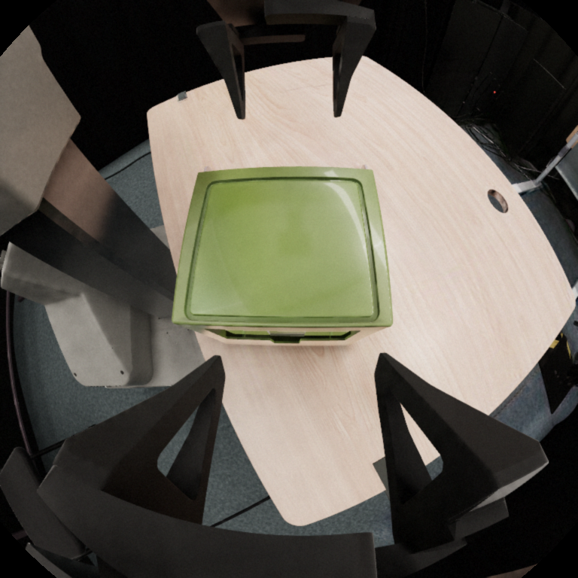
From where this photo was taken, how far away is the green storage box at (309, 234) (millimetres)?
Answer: 163 millimetres
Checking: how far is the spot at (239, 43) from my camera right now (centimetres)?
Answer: 13 centimetres
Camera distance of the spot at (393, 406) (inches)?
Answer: 3 inches
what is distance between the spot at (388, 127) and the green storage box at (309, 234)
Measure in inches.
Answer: 14 inches
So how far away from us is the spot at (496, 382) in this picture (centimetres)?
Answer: 24 centimetres
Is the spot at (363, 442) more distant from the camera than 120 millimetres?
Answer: Yep
